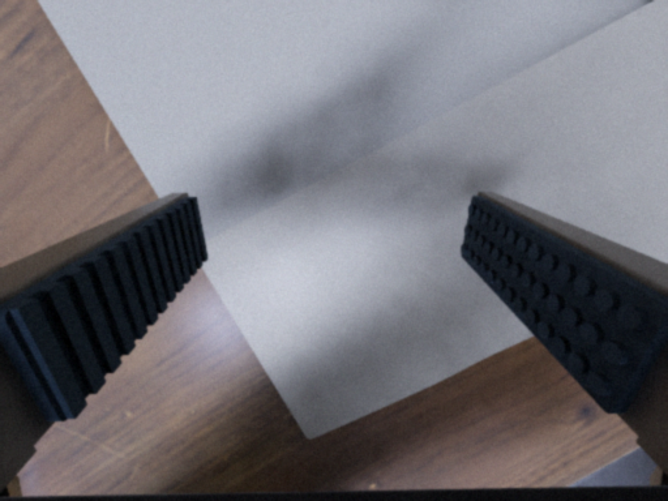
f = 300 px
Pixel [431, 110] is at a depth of 12.9 cm.
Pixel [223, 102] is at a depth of 13.0 cm.
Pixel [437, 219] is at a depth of 13.9 cm.
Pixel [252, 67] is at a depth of 12.7 cm.
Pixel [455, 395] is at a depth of 15.8 cm.
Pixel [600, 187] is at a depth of 13.5 cm.
